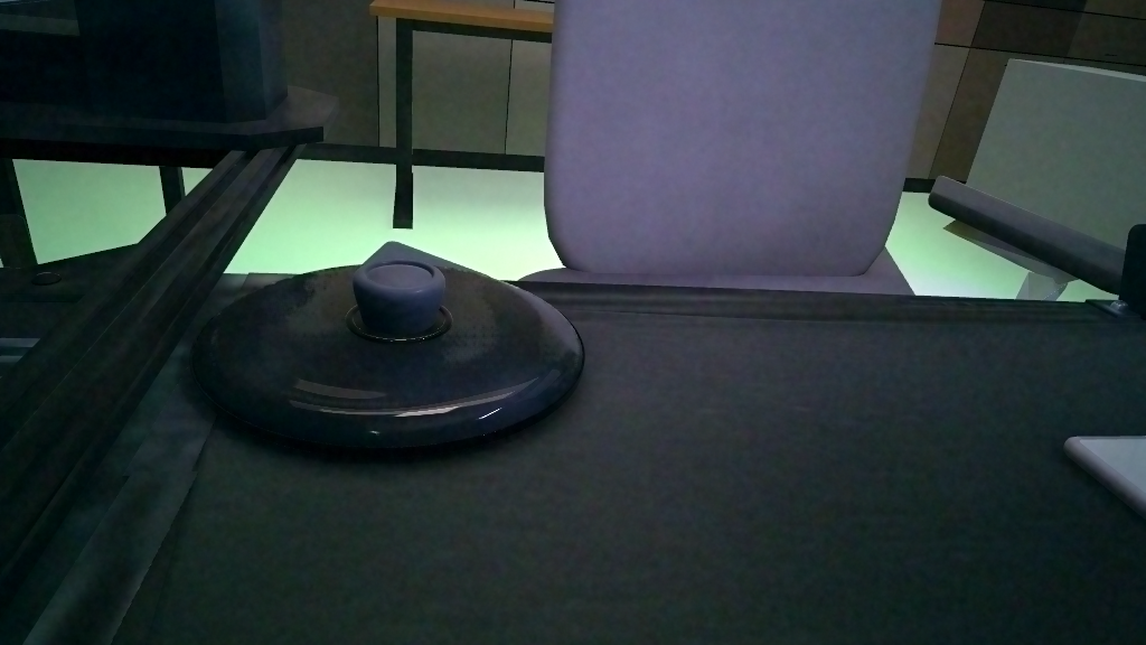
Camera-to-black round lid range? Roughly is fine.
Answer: 21cm.
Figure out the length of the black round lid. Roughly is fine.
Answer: 11cm.
